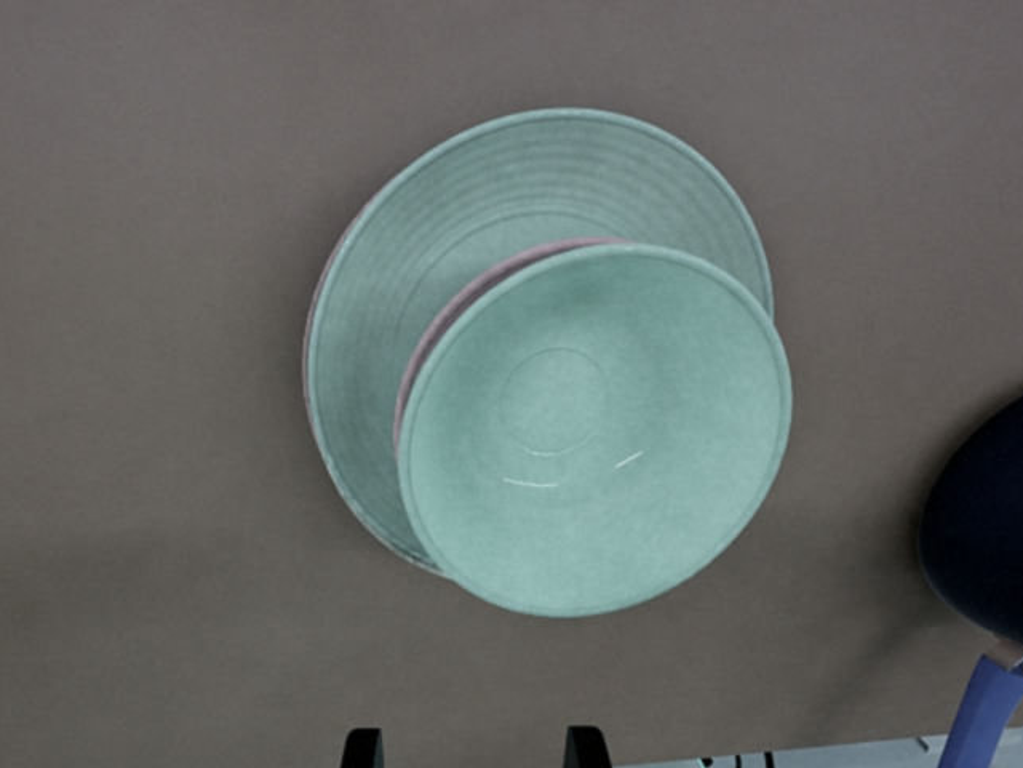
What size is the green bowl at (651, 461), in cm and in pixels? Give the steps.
Actual size: about 13.4 cm
Edges: (449, 576), (741, 283)
Size in pixels = sqrt((741 - 449)^2 + (576 - 283)^2) = 414 px
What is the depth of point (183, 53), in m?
0.222
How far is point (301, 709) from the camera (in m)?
0.369
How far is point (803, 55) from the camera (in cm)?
25.7
